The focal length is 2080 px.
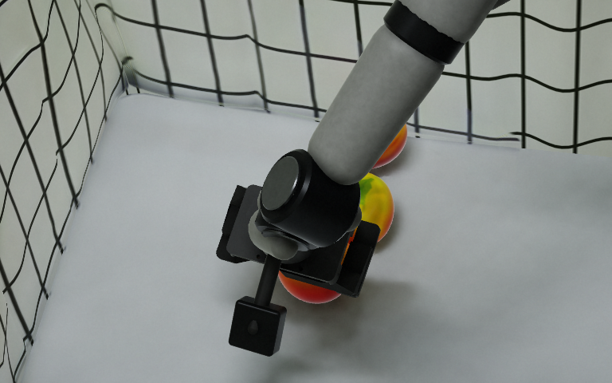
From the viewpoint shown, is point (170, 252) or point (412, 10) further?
point (170, 252)

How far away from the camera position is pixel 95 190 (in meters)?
2.03

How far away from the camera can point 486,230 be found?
196.3 cm

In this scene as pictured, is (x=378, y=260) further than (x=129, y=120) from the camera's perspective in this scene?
No

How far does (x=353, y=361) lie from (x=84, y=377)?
246 mm

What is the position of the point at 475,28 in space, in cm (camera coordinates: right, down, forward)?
(13.1, -12.6, 160.8)

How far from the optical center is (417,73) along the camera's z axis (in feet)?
5.26

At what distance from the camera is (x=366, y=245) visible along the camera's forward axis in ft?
5.97

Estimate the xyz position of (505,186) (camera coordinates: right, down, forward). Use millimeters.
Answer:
(191, -5, 1992)

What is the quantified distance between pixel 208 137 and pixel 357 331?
27.6 centimetres

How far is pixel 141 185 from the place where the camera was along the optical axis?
2.03 m

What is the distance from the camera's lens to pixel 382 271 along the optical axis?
1946mm

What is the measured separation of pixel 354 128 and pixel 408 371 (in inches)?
13.43

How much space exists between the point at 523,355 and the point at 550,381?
0.120 feet

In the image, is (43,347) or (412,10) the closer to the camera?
(412,10)

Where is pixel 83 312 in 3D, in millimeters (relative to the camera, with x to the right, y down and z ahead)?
(-208, 113, 1948)

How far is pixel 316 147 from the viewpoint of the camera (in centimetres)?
163.1

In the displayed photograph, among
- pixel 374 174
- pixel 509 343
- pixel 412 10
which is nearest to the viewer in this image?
pixel 412 10

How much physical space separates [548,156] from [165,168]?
14.69 inches

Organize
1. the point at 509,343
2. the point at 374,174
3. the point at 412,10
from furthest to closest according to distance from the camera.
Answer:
the point at 374,174 > the point at 509,343 > the point at 412,10

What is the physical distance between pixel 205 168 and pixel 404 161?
0.638ft

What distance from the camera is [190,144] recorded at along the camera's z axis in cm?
205.6

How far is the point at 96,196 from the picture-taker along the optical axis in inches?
79.83
